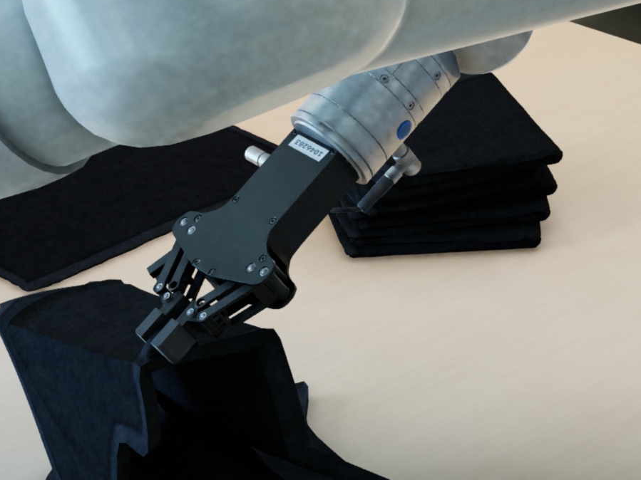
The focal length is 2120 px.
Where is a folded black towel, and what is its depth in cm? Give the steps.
Location: (467, 214)
Opposite edges: (342, 227), (549, 209)
Size in the image = sqrt((549 - 342)^2 + (227 - 209)^2) = 208 px
Physical size ≈ 16.4 cm
Distance from the camera = focal length * physical size / size in the image = 2120 * 16.4 / 208 = 167.2 cm
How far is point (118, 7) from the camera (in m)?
0.67
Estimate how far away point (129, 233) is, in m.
1.72
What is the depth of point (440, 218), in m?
1.67
